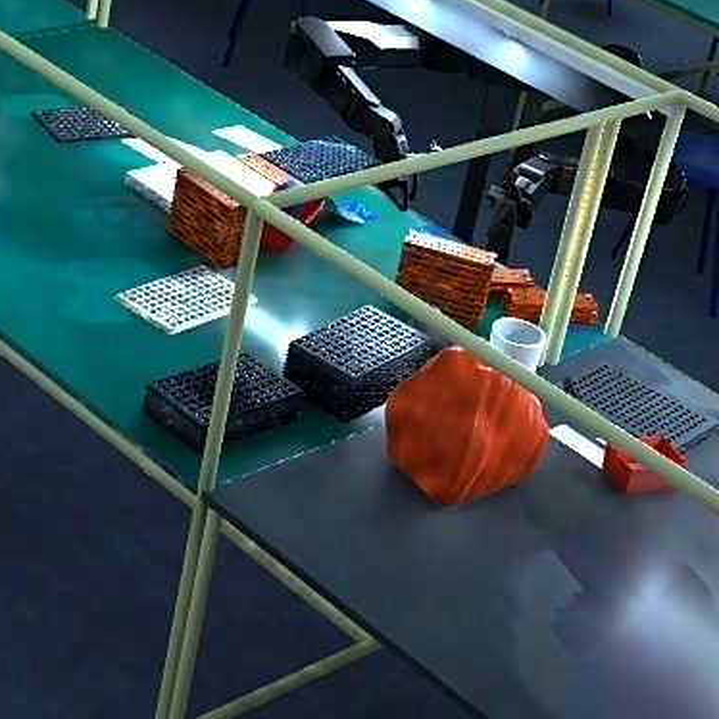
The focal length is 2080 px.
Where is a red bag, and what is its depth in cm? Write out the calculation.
Location: (462, 446)
Edge pixels: (407, 377), (519, 480)
Size in pixels = sqrt((519 - 407)^2 + (480 - 377)^2) = 152 px
Real size: about 29.1 cm
Distance from the camera = focal length * real size / size in pixels = 2080 * 29.1 / 152 = 398.2 cm
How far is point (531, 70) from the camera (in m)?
4.517
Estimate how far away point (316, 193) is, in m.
3.533
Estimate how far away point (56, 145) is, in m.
4.882
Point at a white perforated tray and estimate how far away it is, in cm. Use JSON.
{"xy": [179, 300], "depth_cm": 429.2}
